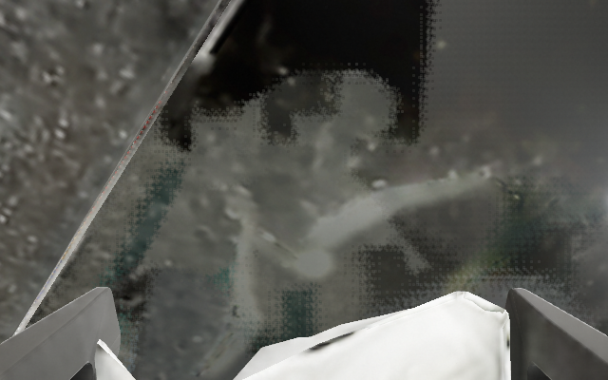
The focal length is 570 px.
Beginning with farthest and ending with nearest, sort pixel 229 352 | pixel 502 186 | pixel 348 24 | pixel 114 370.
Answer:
pixel 229 352
pixel 502 186
pixel 348 24
pixel 114 370

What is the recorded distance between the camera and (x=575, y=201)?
160 mm

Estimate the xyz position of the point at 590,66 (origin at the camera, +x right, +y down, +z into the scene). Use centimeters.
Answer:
(7.0, -3.0, 14.1)

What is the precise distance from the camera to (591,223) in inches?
6.44

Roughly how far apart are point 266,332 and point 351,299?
0.029m

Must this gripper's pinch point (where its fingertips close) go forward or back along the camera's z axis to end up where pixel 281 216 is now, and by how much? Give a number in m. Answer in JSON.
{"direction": "forward", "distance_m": 0.043}

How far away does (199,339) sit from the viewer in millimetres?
180

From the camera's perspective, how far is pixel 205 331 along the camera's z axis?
7.03 inches

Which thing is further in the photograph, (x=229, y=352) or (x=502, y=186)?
(x=229, y=352)

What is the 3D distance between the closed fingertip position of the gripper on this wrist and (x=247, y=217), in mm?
49

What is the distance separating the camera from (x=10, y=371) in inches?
2.99

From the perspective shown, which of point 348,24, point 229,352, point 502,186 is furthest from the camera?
point 229,352

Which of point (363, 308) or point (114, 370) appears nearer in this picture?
point (114, 370)

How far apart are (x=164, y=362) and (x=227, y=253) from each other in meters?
0.048

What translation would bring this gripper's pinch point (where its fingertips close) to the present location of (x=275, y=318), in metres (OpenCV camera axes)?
(-0.010, 0.015, 0.061)

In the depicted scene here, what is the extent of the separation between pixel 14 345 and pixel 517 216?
0.129 m

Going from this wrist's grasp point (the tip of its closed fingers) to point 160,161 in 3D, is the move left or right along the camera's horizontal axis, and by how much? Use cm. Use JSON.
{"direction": "left", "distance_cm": 3.9}

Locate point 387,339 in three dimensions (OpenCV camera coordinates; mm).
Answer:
(14, 25, 95)

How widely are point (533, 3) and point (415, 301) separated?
0.091 meters

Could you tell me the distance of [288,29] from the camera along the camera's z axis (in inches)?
5.26

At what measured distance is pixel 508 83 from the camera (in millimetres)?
142

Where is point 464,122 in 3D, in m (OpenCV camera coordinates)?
(0.041, -0.017, 0.147)

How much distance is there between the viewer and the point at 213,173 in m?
0.151

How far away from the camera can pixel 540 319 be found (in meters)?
0.097

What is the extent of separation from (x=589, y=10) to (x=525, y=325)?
7.7cm

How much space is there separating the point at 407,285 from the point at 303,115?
6.3 centimetres

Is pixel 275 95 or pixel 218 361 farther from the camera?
pixel 218 361
